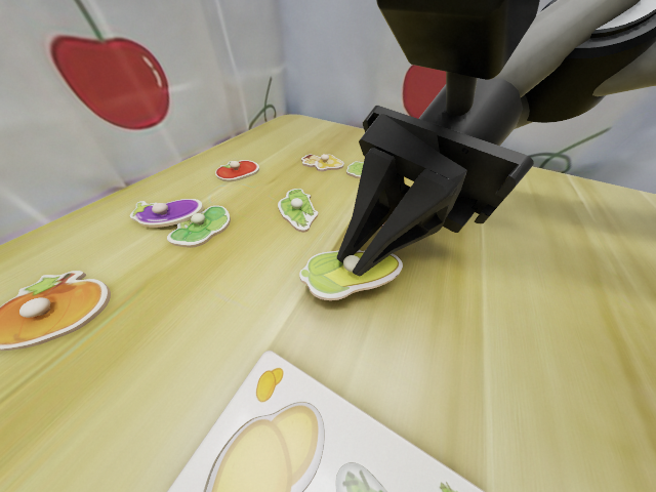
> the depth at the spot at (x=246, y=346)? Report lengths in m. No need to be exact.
0.14
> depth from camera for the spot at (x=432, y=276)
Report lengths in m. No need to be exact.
0.19
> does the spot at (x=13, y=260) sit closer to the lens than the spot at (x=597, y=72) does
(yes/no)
No.
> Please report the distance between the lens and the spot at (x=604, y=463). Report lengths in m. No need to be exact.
0.11
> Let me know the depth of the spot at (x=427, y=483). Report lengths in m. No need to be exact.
0.10
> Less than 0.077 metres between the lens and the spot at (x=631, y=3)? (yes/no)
No.
